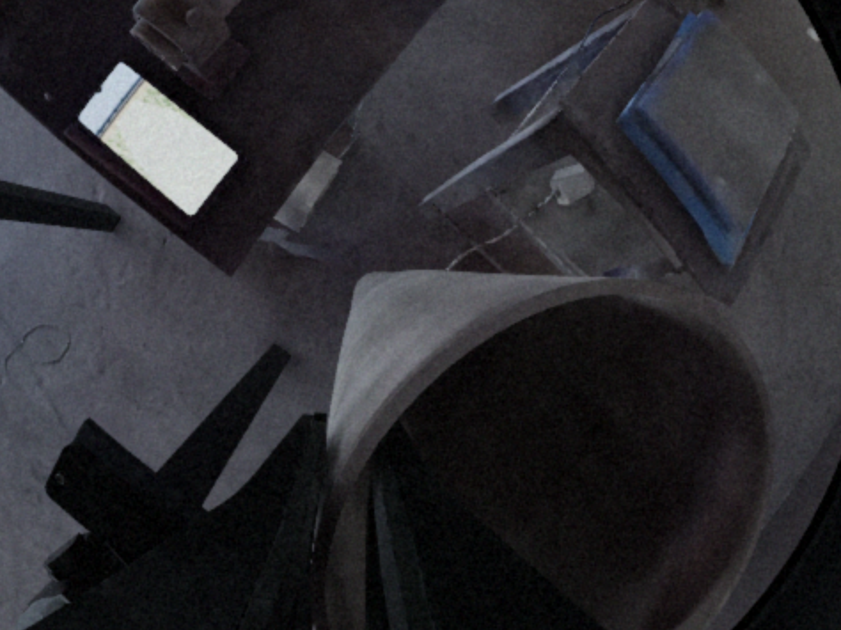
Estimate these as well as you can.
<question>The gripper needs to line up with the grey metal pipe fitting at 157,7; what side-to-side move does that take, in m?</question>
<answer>Left: 0.140 metres</answer>
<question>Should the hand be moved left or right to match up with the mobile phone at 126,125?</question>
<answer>Left</answer>
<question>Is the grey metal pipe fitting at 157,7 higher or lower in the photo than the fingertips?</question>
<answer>Higher</answer>
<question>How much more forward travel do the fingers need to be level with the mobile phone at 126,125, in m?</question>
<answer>About 0.320 metres</answer>
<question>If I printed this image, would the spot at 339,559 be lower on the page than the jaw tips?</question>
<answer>Yes</answer>
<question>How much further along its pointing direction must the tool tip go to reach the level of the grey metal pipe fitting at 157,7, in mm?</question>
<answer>About 239 millimetres</answer>
